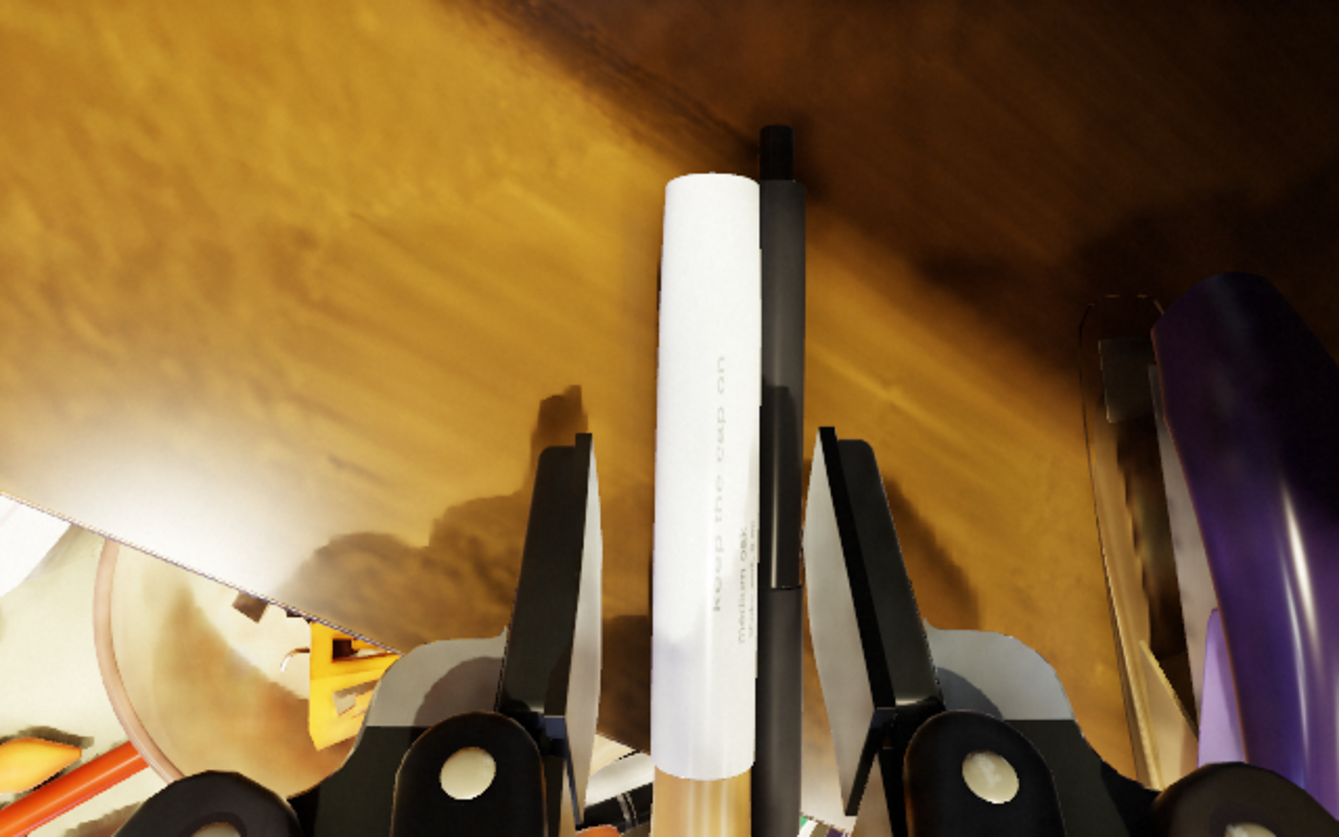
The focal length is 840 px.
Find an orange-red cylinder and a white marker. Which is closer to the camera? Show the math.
Orange-red cylinder: pixel (107, 766), depth ~ 20.7 cm
White marker: pixel (710, 419), depth ~ 12.7 cm
Compare the depths: 12.7 < 20.7
Closer to the camera: white marker
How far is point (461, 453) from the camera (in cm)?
12.9
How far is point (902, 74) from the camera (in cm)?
15.8
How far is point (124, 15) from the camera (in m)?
0.113
